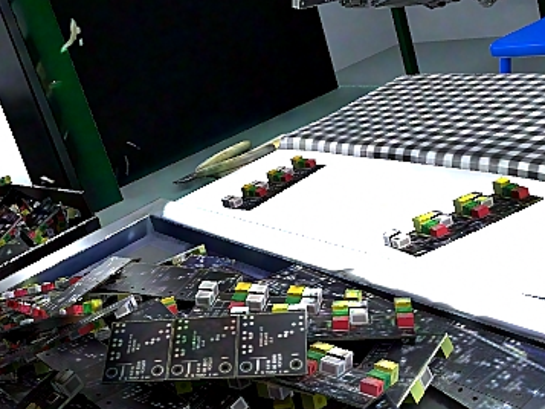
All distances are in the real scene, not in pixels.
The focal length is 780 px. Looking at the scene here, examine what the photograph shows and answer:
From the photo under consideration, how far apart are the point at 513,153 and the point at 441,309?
0.229m

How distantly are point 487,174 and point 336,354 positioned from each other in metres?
0.294

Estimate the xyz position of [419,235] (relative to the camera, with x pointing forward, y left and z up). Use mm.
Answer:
(572, -102, -22)

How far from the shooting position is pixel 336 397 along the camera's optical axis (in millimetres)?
374

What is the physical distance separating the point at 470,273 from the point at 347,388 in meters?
0.146

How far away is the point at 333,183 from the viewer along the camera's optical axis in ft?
2.387

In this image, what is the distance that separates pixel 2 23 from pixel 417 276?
1.954 feet

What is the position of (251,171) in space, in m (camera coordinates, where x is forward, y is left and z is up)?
(0.836, 0.024, 0.035)

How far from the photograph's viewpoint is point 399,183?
68.1cm

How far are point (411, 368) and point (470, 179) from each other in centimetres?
26.9

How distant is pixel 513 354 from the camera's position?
41.1 centimetres

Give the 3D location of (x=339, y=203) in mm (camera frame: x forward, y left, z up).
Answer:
(676, -55, 1)

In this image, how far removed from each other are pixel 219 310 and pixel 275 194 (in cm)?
25.4

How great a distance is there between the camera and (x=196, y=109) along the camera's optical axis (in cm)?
100.0

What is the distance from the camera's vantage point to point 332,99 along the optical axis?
1067 mm

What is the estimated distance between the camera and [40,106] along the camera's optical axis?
34.21 inches

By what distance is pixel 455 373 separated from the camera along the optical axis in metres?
0.414

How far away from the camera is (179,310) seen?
54.2 cm
